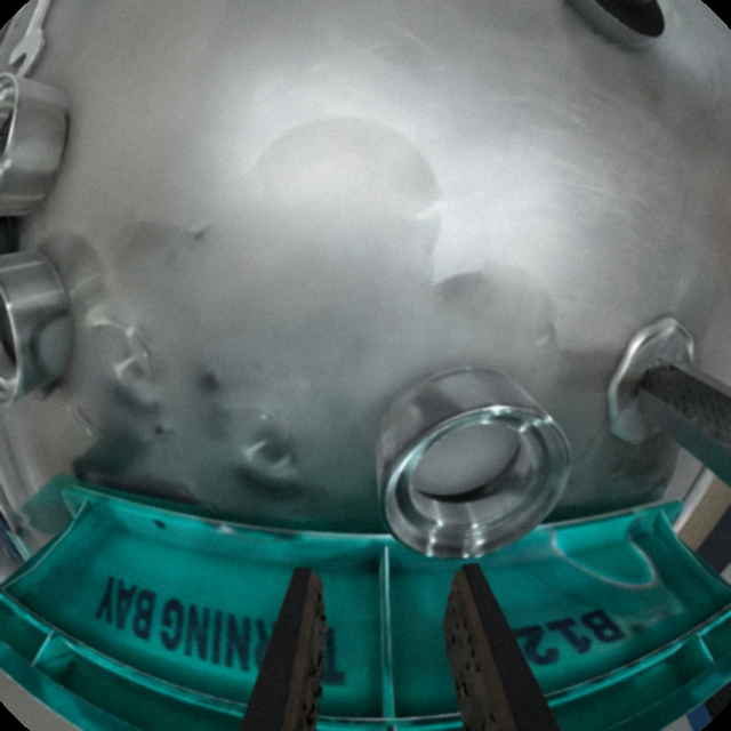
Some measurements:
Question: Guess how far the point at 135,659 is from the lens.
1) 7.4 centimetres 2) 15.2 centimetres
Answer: 1) 7.4 centimetres

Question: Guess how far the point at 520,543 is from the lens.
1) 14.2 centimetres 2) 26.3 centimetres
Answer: 1) 14.2 centimetres

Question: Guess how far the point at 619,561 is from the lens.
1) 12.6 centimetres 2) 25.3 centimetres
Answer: 1) 12.6 centimetres

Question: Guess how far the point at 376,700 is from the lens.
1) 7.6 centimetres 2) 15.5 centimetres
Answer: 1) 7.6 centimetres

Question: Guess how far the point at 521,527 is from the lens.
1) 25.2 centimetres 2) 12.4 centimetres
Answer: 2) 12.4 centimetres

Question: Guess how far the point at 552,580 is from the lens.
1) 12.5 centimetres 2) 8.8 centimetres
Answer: 1) 12.5 centimetres

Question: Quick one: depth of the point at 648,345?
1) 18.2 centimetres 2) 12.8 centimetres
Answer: 2) 12.8 centimetres

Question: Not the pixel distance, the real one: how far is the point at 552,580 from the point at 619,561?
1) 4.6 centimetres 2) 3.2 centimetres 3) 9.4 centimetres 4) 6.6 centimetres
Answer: 1) 4.6 centimetres

